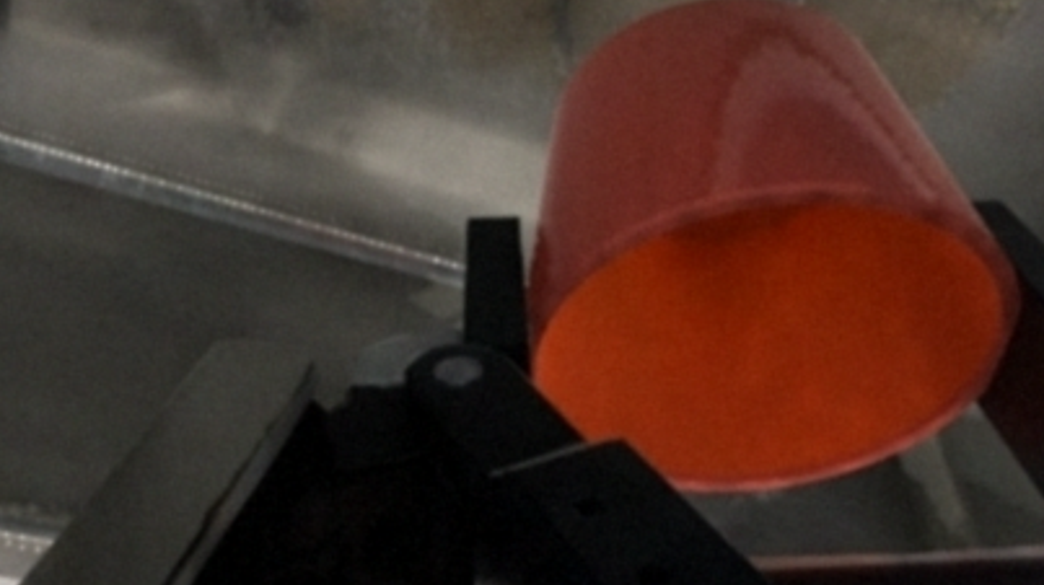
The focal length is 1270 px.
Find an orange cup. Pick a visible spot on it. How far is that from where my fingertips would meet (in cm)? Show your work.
Where the fingertips would meet: at (725, 250), depth: about 17.2 cm
Orange cup: at (757, 244), depth: about 18.6 cm
Ahead = object depth - fingertip depth = 18.6 - 17.2 = 1.4 cm
Right of the fingertips: about 0.7 cm
Down from the fingertips: about 0.0 cm
Total distance = sqrt(ahead^2 + right^2 + down^2) = sqrt(1.4^2 + 0.7^2 + 0.0^2) = 1.6 cm
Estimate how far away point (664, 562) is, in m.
0.087
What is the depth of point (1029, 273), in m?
0.143
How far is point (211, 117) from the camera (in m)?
0.224
